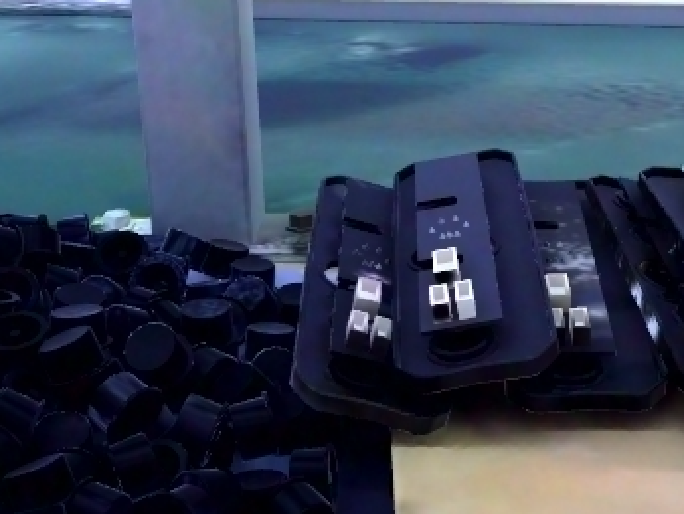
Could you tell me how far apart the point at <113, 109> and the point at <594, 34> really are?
32.3 centimeters
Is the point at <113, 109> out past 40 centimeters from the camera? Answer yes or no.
yes
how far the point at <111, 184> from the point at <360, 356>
29.7 centimeters
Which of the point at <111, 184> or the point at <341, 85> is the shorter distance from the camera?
the point at <111, 184>
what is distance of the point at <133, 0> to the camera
57.8 centimeters
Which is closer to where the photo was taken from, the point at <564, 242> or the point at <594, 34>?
the point at <564, 242>
